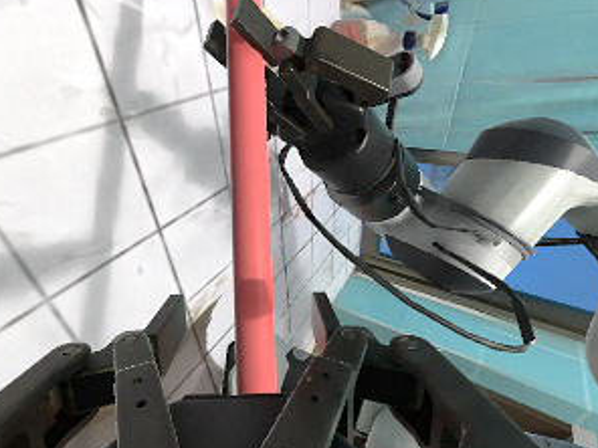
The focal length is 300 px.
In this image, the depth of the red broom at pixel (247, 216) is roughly 0.176 meters.
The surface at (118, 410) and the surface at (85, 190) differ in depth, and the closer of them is the surface at (118, 410).
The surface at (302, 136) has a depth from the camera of 0.258 meters.
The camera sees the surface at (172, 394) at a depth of 0.499 meters.
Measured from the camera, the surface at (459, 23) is 0.640 meters away.
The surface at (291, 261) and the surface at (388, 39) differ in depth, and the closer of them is the surface at (388, 39).
